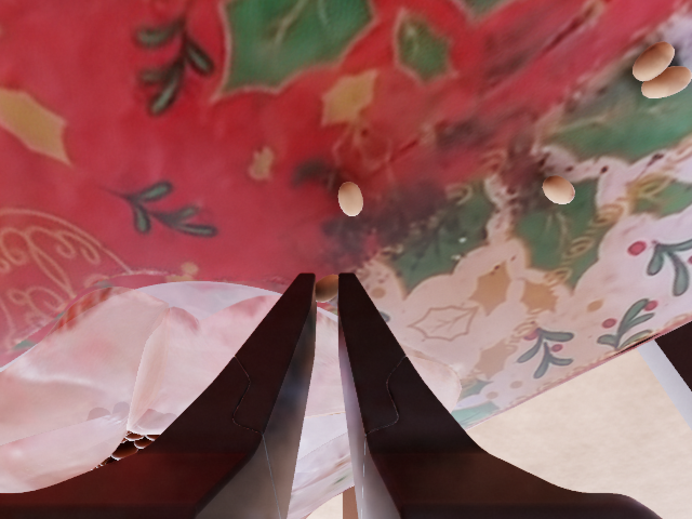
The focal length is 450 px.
### please estimate depth for the bean near [325, 294]
Measure in inches.
4.3 inches

### Which sits in front relative to the camera, point [57, 497] or point [604, 387]?
point [57, 497]

### distance from camera to point [295, 302]? Measure in inches.
3.9 inches

### Let me check the distance from point [604, 387] to the bean near [325, 294]. Measure in inches.
65.4 inches

### Estimate depth: point [562, 387]. Measure in inches.
57.6 inches

### the camera and point [369, 425] more than 4.8 inches apart? Write 1 for yes and 0 for no.
0

### distance camera point [375, 514]
Measure in inches.
2.5 inches

